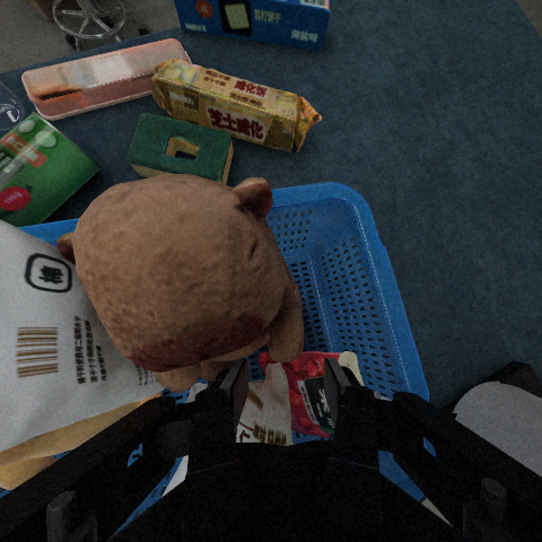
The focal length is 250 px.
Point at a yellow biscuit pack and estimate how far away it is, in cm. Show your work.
Position in the image: (176, 90)
Edge pixels: (153, 82), (309, 129)
Span in the image = √((309 − 153)² + (129 − 82)²) = 163 px
Actual span ≈ 18.2 cm
Distance from the camera = focal length × actual span ÷ span in the image = 250 × 18.2 ÷ 163 = 27.9 cm
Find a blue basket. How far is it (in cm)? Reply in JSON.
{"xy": [325, 203], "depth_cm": 22.6}
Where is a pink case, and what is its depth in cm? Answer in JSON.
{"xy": [77, 85], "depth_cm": 29.4}
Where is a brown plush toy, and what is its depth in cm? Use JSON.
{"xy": [171, 274], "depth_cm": 9.9}
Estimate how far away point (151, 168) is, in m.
0.285
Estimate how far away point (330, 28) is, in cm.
39.0
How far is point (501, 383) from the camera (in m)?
0.297
